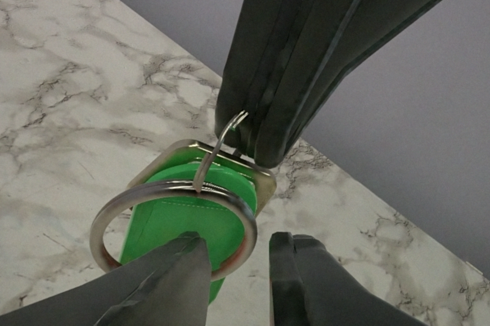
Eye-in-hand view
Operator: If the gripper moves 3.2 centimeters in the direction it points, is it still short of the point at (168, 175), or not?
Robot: no
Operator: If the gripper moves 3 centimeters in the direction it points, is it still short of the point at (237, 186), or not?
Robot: no
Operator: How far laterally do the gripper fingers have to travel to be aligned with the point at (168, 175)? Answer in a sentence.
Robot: It's 1.3 centimeters to the left.
